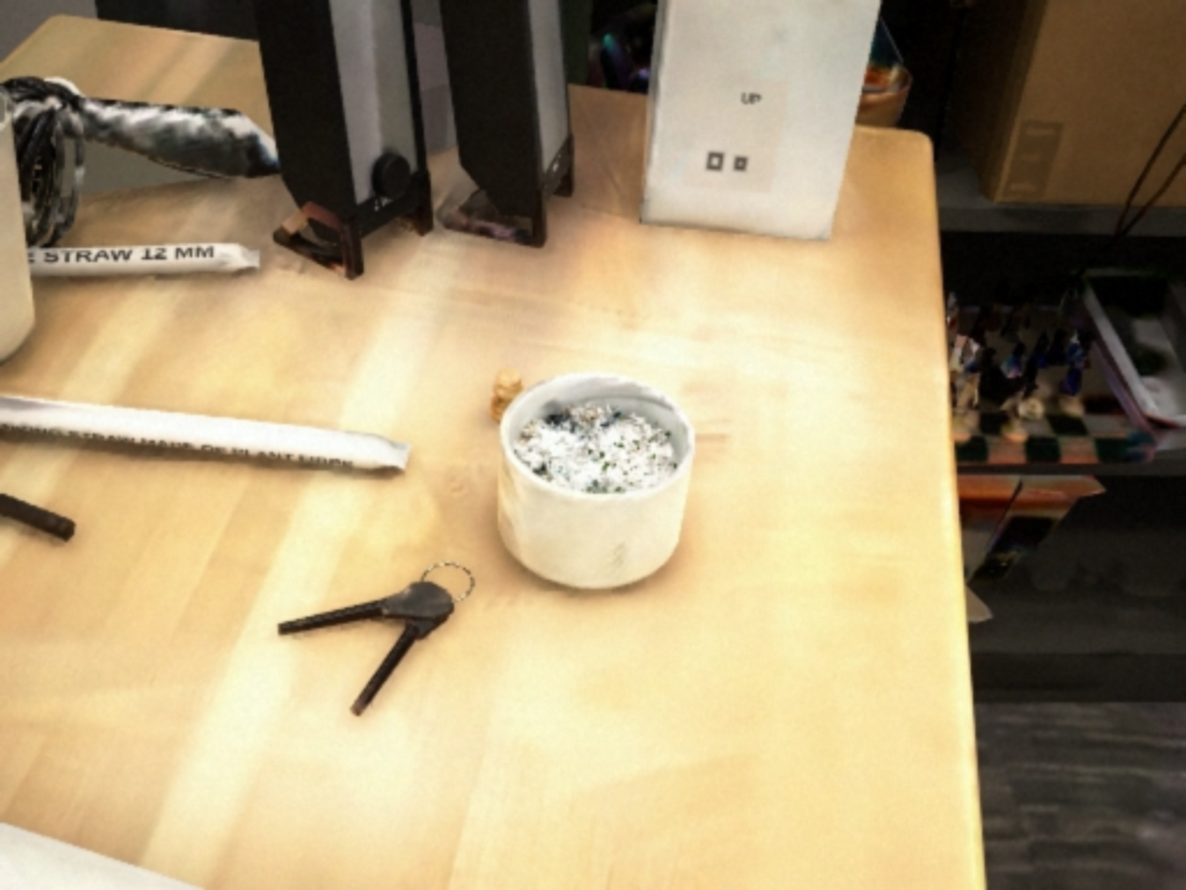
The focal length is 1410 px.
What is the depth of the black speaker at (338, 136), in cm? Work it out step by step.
Actual size ~ 7.8 cm
Edge pixels: (276, 142), (423, 129)
Size in the image = sqrt((423 - 276)**2 + (142 - 129)**2) = 148 px
Depth = focal length * actual size / size in the image = 1410 * 7.8 / 148 = 74.3 cm
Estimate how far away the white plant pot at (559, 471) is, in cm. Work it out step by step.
Actual size ~ 9.4 cm
Edge pixels: (596, 373), (596, 588)
Size in the image = 588 - 373 = 215 px
Depth = focal length * actual size / size in the image = 1410 * 9.4 / 215 = 61.6 cm
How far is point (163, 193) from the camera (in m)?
0.796
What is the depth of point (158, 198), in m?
0.792
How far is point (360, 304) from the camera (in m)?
0.729
